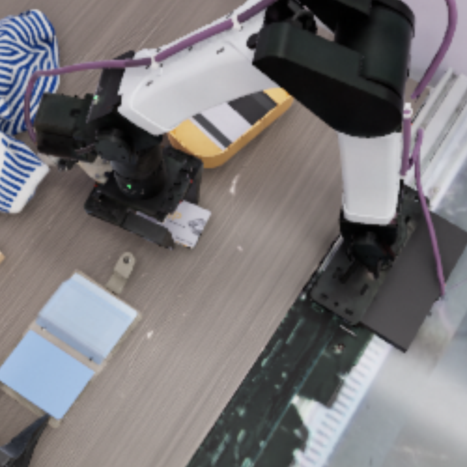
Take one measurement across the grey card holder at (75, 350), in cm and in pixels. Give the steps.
Physical size: about 21.5 cm
Opposite edges: (20, 404), (136, 260)
Size in the image = sqrt((136 - 20)^2 + (404 - 260)^2) = 185 px
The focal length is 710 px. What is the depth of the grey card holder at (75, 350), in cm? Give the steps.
Distance = focal length * physical size / size in the image = 710 * 21.5 / 185 = 82.5 cm
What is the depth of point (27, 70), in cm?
92.8
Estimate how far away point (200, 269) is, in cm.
90.0
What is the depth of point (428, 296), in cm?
89.0
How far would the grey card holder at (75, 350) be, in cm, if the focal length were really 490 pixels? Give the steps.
Distance = focal length * physical size / size in the image = 490 * 21.5 / 185 = 56.9 cm
